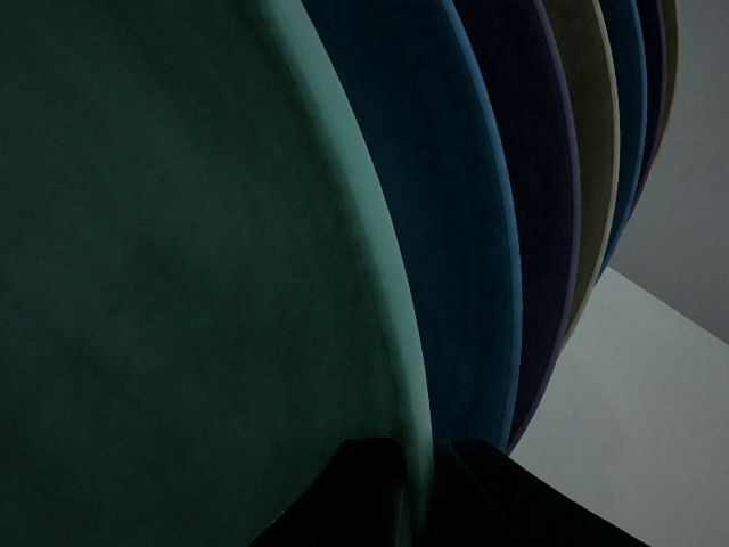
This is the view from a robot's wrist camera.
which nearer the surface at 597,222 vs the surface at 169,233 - the surface at 169,233
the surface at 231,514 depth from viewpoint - 11.3 cm
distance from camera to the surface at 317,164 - 8.3 cm
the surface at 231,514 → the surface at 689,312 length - 47.0 cm
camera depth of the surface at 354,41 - 12.4 cm
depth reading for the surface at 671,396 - 43.0 cm
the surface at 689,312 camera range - 51.5 cm
